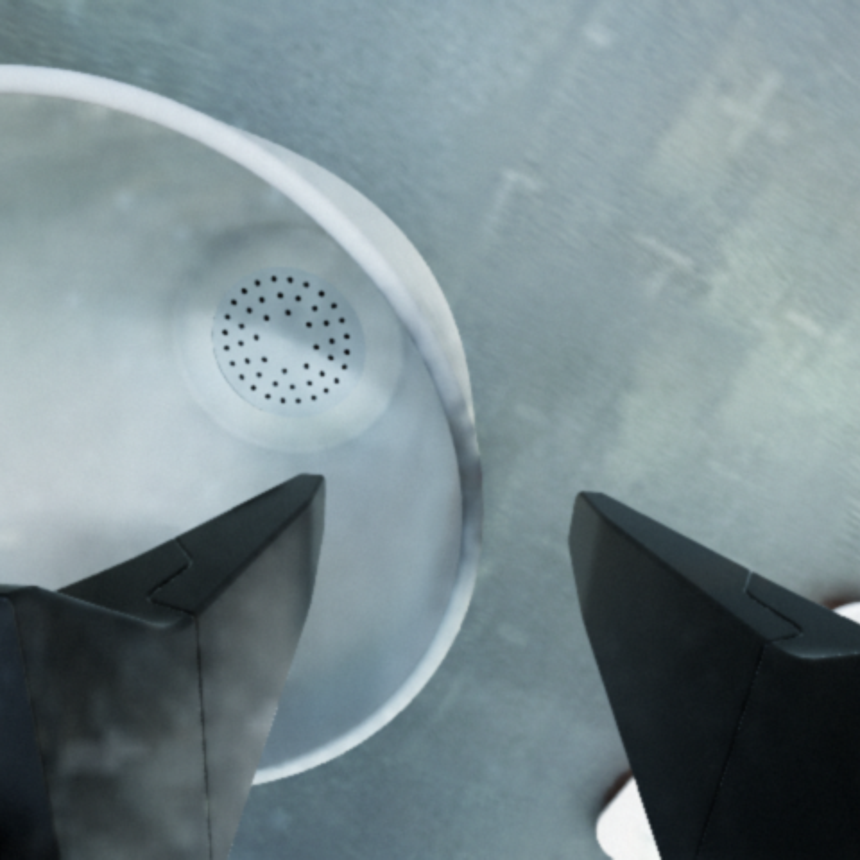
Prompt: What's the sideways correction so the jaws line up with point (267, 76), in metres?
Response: 0.046 metres left

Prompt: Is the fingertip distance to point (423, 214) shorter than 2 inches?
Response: no

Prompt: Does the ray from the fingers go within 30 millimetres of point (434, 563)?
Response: yes

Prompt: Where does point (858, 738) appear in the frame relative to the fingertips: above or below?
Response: below

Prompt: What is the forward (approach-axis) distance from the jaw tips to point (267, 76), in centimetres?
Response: 10.5 centimetres

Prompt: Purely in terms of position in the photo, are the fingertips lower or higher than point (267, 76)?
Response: lower

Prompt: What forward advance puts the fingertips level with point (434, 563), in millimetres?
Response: 12 millimetres

